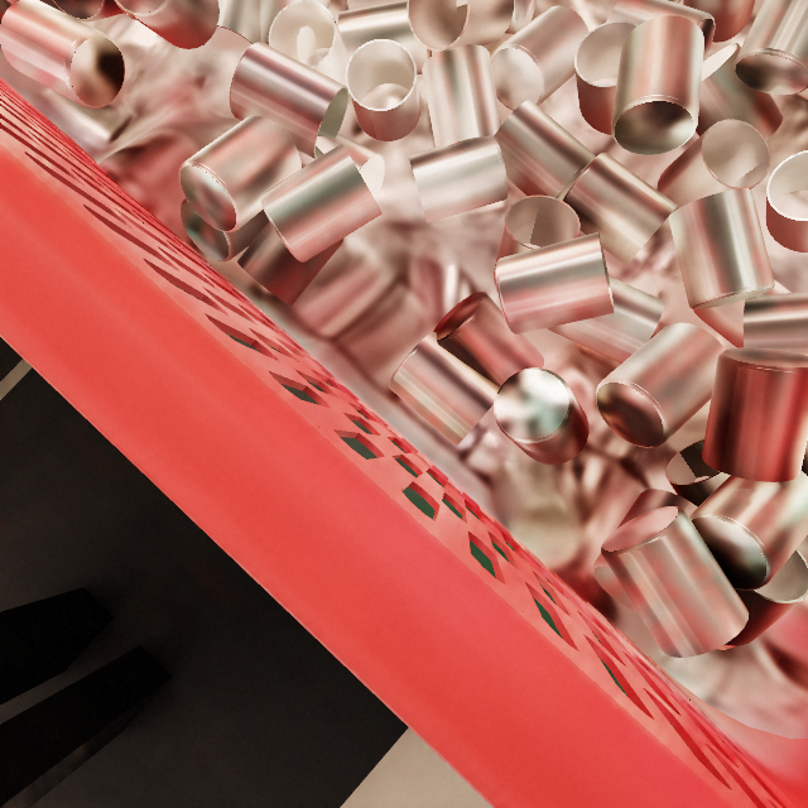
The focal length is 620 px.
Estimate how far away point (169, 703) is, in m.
0.693
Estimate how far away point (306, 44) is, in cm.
24.5
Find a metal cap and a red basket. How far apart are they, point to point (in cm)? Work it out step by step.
Metal cap: pixel (744, 419), depth: about 17.0 cm
Red basket: pixel (205, 443), depth: about 7.3 cm
Gap in the image plane: about 11.6 cm
Depth gap = 17.0 - 7.3 = 9.7 cm
Distance = sqrt(gap in the image plane^2 + depth gap^2) = sqrt(11.6^2 + 9.7^2) = 15.1 cm
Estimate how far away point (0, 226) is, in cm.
7.8
